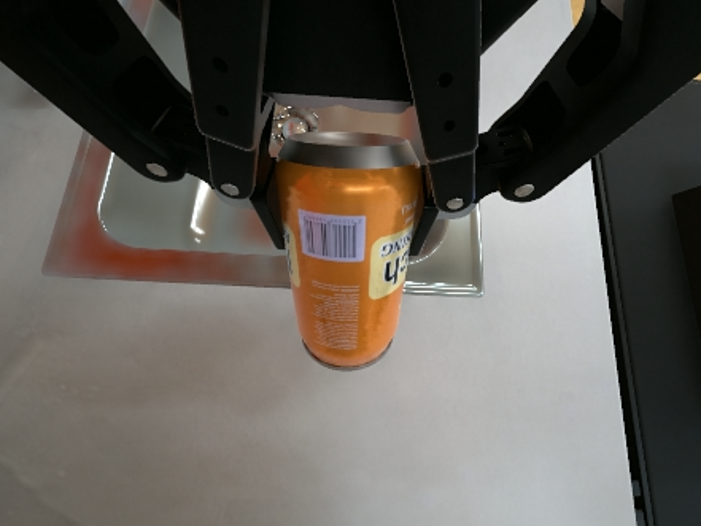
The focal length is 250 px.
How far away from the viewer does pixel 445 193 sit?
7.0cm

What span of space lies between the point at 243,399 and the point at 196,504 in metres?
0.072

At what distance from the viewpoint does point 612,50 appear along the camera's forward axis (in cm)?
5.1

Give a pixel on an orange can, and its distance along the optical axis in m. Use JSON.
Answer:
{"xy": [336, 277], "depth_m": 0.091}

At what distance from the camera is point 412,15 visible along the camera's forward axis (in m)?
0.033

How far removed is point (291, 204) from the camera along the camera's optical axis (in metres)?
0.083

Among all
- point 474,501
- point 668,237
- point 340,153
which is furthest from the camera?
point 668,237

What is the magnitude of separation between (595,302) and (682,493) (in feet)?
0.690

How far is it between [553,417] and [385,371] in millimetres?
137

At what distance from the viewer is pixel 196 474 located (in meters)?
0.193

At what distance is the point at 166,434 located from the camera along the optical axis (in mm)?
197

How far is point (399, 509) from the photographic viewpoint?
0.185m

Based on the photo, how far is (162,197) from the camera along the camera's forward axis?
0.936 ft

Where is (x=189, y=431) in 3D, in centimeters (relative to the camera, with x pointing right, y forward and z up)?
(-11.7, 19.7, -12.3)

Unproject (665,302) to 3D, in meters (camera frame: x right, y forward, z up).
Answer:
(0.342, 0.245, -0.041)

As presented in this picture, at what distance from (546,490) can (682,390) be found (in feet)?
0.662

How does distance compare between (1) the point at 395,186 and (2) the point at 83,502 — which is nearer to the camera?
(1) the point at 395,186

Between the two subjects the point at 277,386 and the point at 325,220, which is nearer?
the point at 325,220
